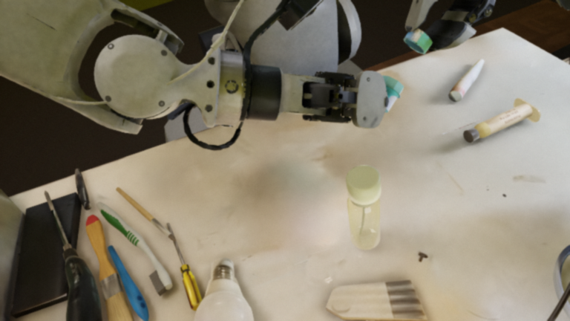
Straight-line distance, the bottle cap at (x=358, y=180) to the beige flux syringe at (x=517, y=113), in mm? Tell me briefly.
It's about 275 mm.

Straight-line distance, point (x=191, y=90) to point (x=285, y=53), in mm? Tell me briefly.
It's about 342 mm.

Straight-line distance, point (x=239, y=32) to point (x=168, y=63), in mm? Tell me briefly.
It's about 327 mm.

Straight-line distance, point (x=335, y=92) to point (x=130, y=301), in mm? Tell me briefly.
It's about 295 mm.

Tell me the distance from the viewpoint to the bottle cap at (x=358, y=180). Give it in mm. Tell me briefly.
It's about 351 mm away.

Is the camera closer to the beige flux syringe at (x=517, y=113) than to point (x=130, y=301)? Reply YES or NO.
NO

